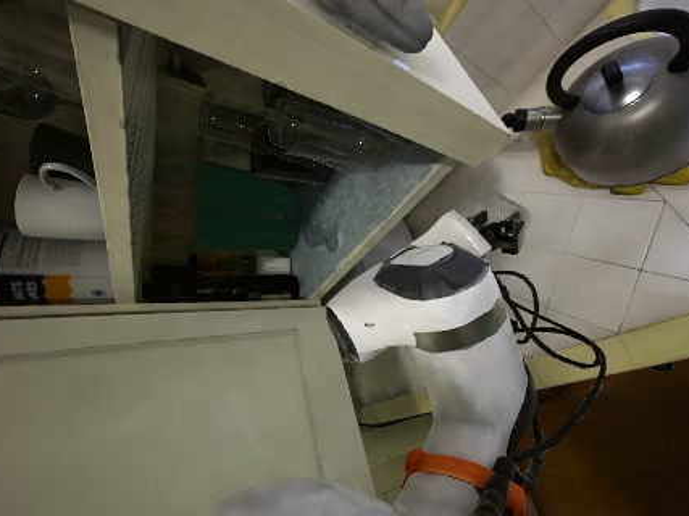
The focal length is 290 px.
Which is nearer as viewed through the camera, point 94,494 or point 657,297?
point 94,494

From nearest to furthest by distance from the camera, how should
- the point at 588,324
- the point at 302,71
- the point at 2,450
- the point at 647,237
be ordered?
1. the point at 302,71
2. the point at 2,450
3. the point at 647,237
4. the point at 588,324

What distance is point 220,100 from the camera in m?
0.517

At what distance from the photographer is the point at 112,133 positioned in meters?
0.221

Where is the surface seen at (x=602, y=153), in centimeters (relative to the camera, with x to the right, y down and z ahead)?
(36.8, -14.7, 37.6)

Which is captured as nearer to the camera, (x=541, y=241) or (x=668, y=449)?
(x=541, y=241)

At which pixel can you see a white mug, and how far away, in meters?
[62, 218], 0.397 meters

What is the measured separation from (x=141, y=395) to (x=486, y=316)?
1.362 ft

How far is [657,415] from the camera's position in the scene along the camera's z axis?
961 mm

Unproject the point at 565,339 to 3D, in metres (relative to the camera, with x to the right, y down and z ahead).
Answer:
(0.412, 0.151, 0.496)

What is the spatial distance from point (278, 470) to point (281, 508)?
363 millimetres

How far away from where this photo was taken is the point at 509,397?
22.7 cm

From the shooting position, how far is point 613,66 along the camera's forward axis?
0.328 m

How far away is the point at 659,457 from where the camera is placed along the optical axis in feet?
3.120

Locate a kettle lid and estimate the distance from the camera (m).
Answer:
[602, 91], 0.358 m

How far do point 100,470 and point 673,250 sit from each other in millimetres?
786

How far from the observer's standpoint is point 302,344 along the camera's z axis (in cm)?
50.1

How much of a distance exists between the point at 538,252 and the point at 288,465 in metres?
0.573

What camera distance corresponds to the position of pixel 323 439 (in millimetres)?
426
